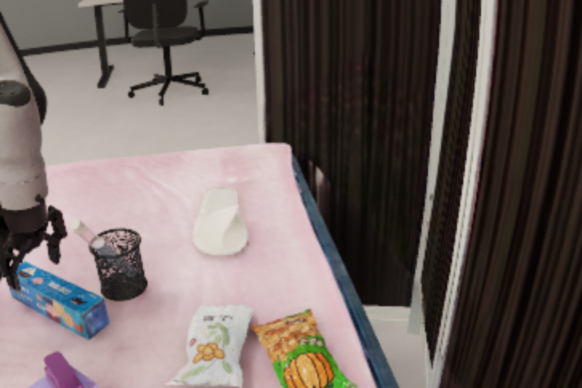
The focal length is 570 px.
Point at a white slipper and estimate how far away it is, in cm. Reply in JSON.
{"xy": [212, 225], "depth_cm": 111.1}
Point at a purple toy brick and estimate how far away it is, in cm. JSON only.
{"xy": [61, 382], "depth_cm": 62.2}
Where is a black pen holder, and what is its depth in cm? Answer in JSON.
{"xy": [121, 287], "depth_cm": 92.5}
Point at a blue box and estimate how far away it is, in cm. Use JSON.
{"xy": [60, 303], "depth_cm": 84.4}
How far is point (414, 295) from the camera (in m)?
1.812
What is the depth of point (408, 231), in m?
1.722
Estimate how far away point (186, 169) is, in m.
1.406
